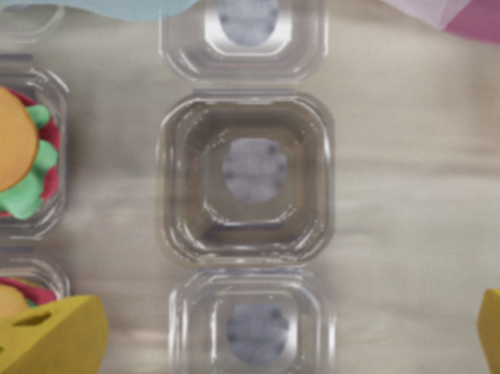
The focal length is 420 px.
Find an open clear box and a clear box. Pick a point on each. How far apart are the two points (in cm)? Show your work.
Open clear box: at (278, 132), depth ≈ 21.3 cm
Clear box: at (293, 333), depth ≈ 21.8 cm
Difference across the image ≈ 10.6 cm
Depth difference = 21.8 − 21.3 = 0.5 cm
Distance = √(difference across the image² + depth difference²) = √(10.6² + 0.5²) = 10.6 cm
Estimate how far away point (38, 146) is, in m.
0.19
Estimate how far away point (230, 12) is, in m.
0.22
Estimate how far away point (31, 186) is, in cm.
19.1
